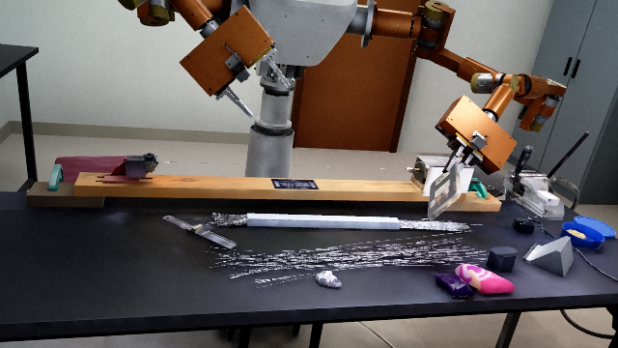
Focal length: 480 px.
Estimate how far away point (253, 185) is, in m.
1.04
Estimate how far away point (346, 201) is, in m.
1.14
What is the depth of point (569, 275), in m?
0.96
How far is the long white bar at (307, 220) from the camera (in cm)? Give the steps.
Actual size ~ 33.1 cm
Endpoints: (247, 219), (400, 223)
Size in the image = sqrt((400 - 247)**2 + (223 - 219)**2) = 153 px
Distance from the camera = focal length * actual size / size in the image = 480 * 33.1 / 153 = 103.8 cm
